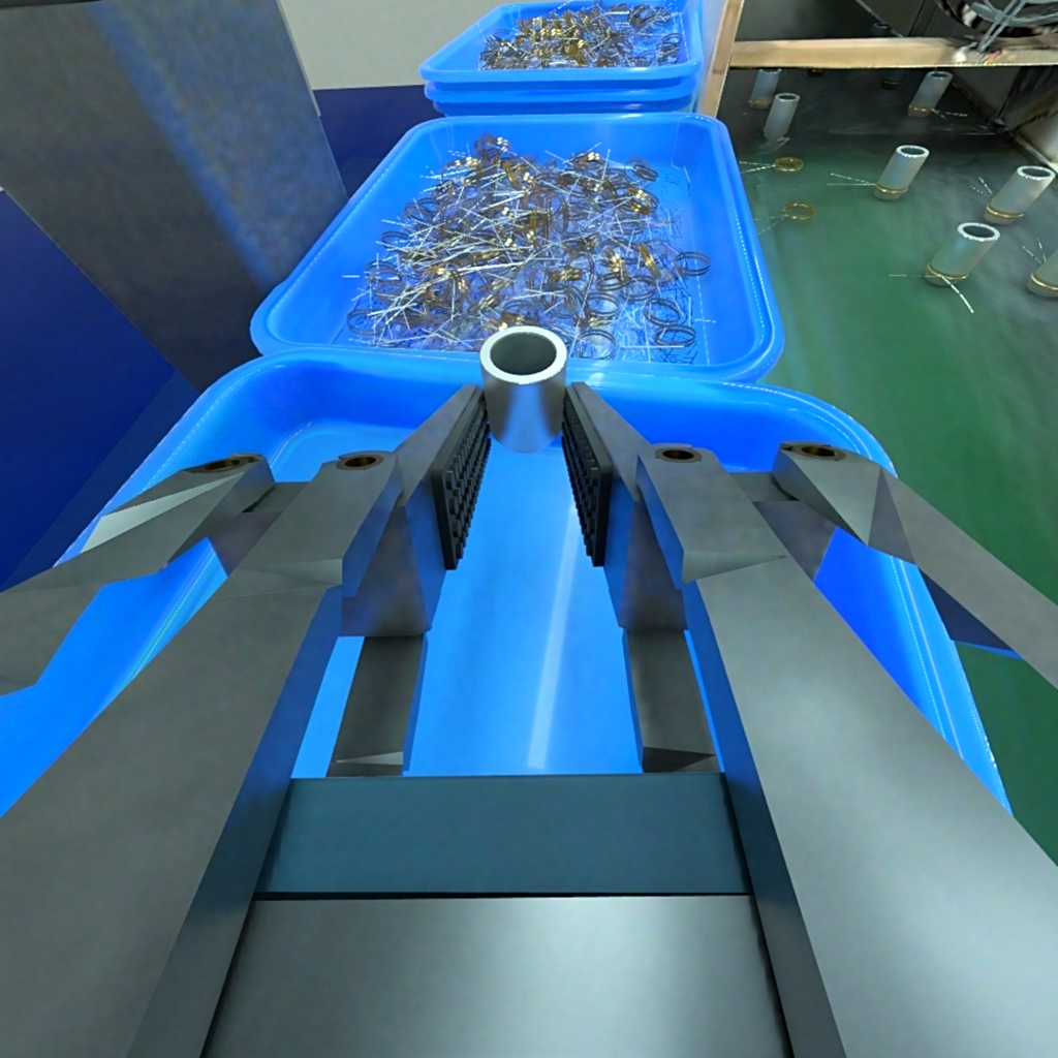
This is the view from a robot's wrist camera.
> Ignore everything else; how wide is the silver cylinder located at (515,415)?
approximately 24mm
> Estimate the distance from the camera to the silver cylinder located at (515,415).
approximately 115mm
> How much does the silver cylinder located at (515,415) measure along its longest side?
approximately 37mm
